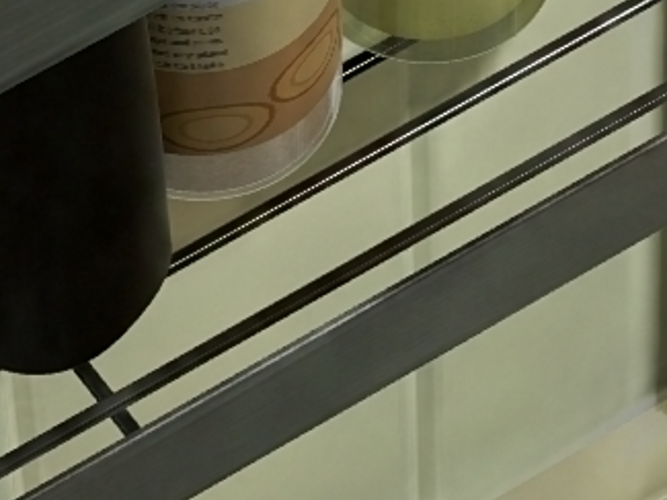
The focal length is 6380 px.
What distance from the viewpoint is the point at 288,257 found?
1.14 m

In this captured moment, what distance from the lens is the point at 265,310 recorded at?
3.301 ft

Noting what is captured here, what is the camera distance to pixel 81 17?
884 mm

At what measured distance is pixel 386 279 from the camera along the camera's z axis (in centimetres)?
116.0

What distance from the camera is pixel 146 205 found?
0.98 metres

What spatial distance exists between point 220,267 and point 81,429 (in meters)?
0.13

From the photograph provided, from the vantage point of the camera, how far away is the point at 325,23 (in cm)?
99.8

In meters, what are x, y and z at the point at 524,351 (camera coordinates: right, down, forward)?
(0.036, 0.019, 1.208)

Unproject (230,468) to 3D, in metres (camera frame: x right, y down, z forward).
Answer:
(-0.016, 0.034, 0.995)

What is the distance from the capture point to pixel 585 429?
1244 mm

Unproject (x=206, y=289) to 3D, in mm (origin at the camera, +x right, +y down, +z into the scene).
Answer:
(-22, 7, 1126)

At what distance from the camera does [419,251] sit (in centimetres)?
116.2

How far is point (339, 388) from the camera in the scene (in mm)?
998
